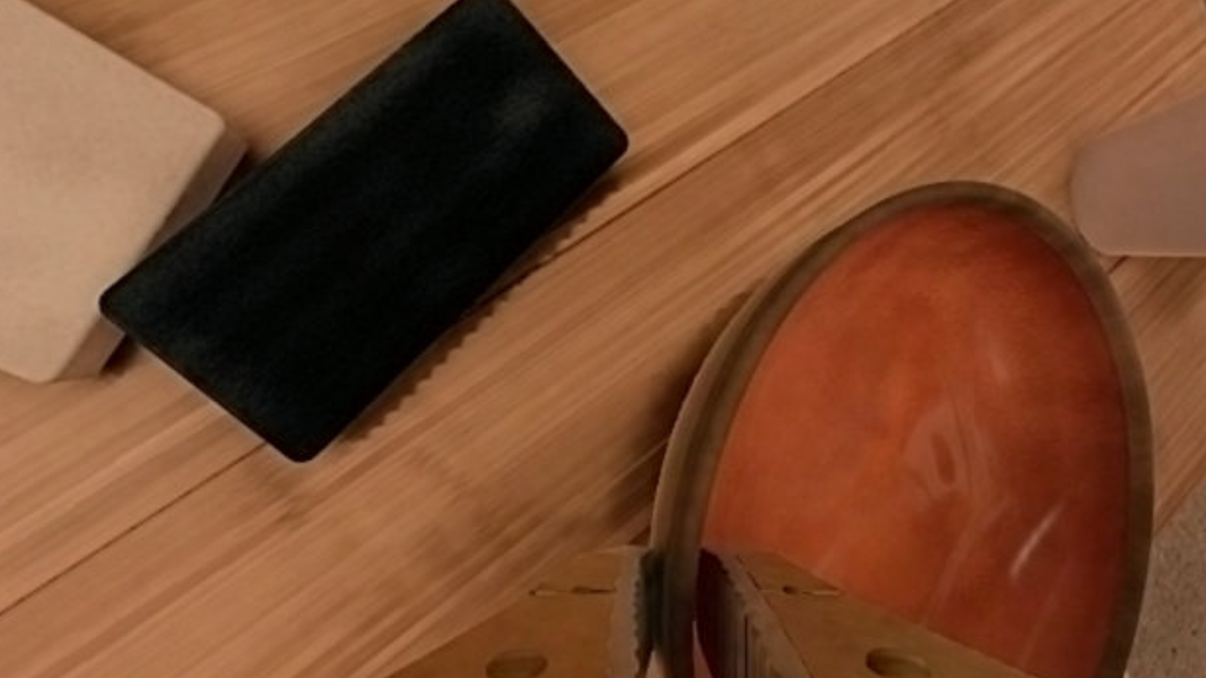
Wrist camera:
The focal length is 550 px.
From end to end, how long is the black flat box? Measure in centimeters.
12.8 centimetres
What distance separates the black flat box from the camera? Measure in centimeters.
14.2 centimetres
